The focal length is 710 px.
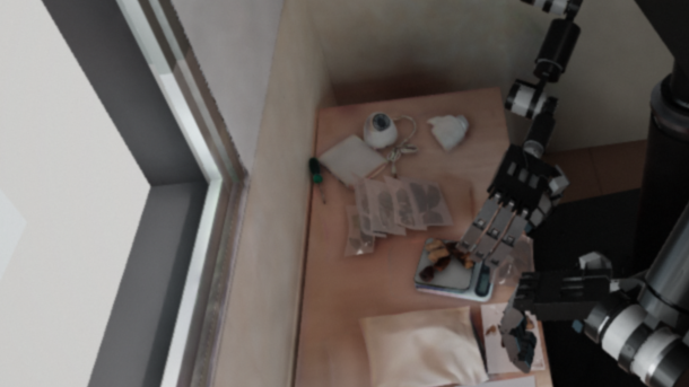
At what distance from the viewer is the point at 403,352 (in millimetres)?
1444

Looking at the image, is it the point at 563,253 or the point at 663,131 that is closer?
the point at 663,131

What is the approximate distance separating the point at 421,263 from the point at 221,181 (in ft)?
1.75

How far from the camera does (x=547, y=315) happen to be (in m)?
1.17

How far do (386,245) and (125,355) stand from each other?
0.70m

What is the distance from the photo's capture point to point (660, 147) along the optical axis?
1.36 meters

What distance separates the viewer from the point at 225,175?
4.320 ft

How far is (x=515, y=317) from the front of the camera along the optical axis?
1199 millimetres

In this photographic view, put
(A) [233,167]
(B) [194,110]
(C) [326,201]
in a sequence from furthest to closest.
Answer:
(C) [326,201] → (A) [233,167] → (B) [194,110]

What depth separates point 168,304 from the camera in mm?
1227

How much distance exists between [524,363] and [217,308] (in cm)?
52.9

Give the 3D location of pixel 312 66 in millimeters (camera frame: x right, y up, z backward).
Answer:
(-95, 376, -2089)

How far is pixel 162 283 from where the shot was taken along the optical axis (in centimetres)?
125.9

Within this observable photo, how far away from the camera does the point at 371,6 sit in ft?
7.00

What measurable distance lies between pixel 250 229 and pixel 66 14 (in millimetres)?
497

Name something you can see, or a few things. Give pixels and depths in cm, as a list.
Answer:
- filled zip lock bag (426, 192): 173.6 cm
- white crumpled tissue (452, 129): 186.2 cm
- beige pouch (453, 352): 143.5 cm
- white flat square (342, 158): 191.3 cm
- digital scale (464, 288): 154.0 cm

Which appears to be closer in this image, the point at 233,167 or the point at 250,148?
the point at 233,167

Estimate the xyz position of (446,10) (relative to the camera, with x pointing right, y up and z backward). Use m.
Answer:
(0.313, 0.561, -2.143)
